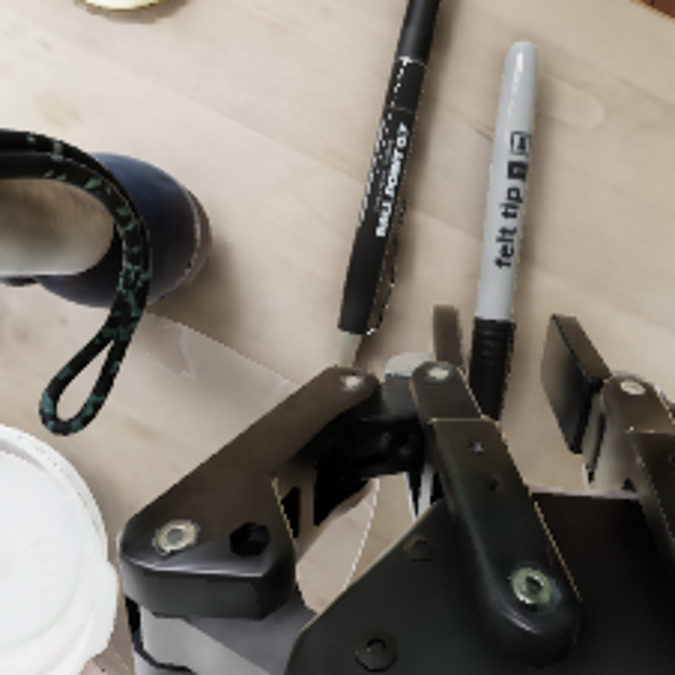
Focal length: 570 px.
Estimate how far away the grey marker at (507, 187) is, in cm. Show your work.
True size ~ 8.4 cm
Edge pixels: (493, 318), (524, 42)
Size in pixels = sqrt((524 - 493)**2 + (318 - 42)**2) = 278 px
Distance from the camera = focal length * true size / size in pixels = 570 * 8.4 / 278 = 17.2 cm
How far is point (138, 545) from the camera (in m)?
0.076
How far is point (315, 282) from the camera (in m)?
0.184
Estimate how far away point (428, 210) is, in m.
0.184
